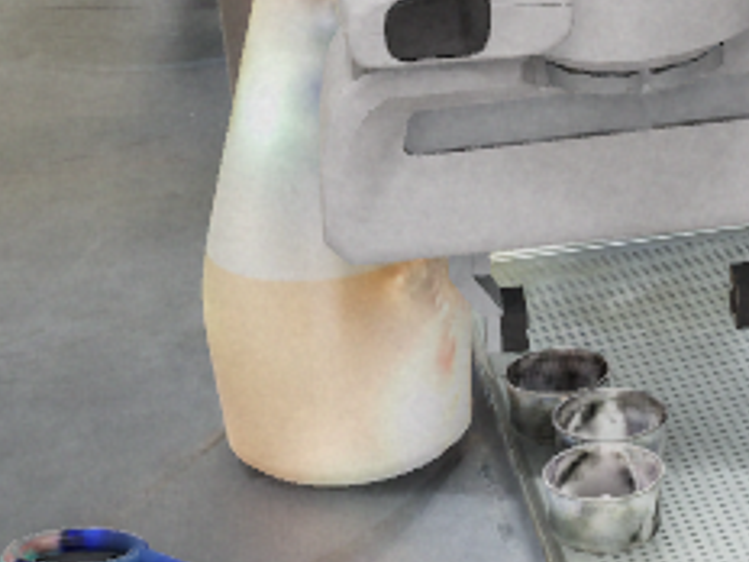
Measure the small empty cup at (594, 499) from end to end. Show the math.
True size ≈ 3.9 cm
Endpoints: (548, 499), (661, 499)
Size in pixels = 661 − 548 = 113 px
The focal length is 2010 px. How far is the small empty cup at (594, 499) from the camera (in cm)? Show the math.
Depth = focal length × true size / size in pixels = 2010 × 3.9 / 113 = 69.4 cm
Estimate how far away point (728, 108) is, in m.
0.62
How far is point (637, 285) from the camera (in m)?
0.90
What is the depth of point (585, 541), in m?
0.71
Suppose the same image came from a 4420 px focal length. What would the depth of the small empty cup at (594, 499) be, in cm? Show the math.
Depth = focal length × true size / size in pixels = 4420 × 3.9 / 113 = 152.5 cm
